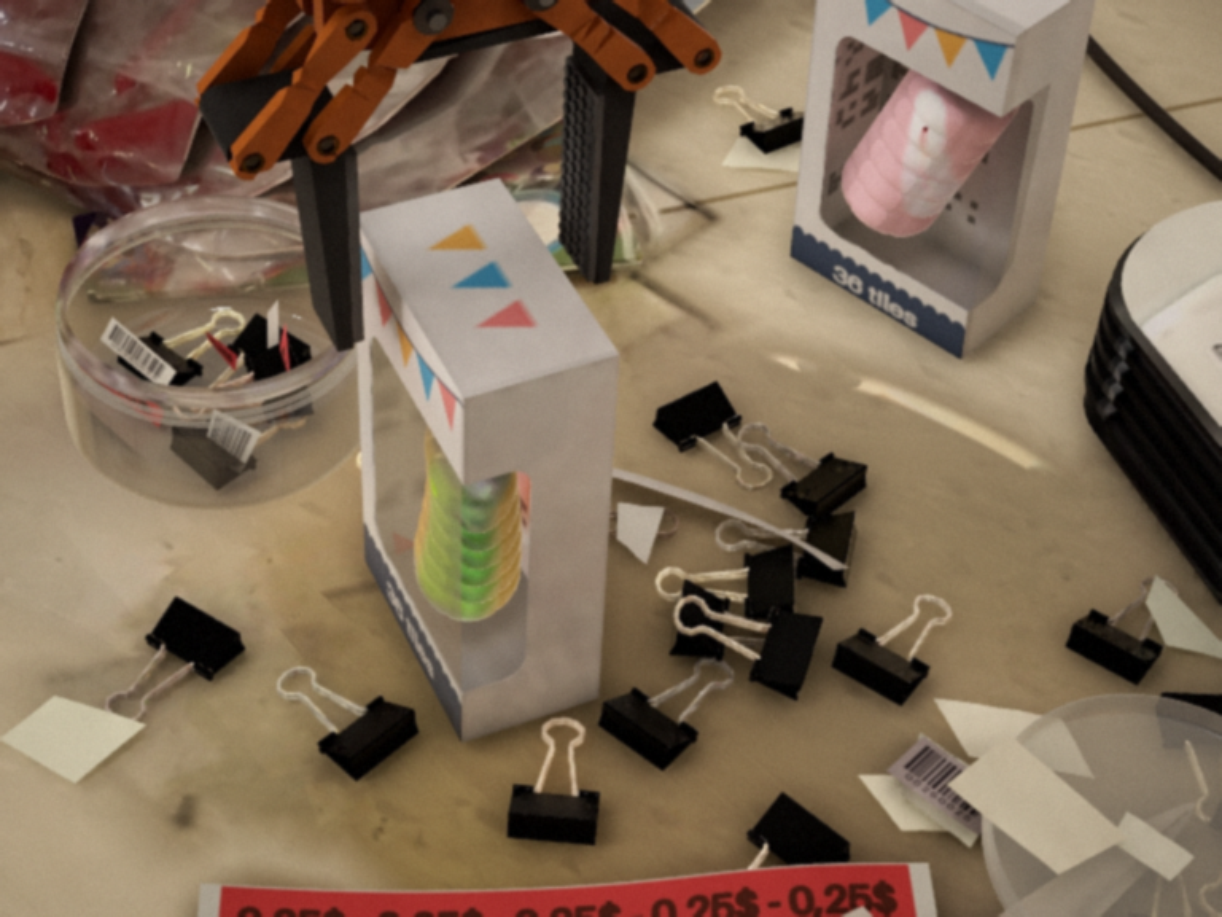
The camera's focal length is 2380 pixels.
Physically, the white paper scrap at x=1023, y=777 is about 4.0 centimeters in length.
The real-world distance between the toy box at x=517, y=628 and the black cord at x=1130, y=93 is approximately 40.3 centimeters.
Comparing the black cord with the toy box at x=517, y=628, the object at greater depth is the black cord.
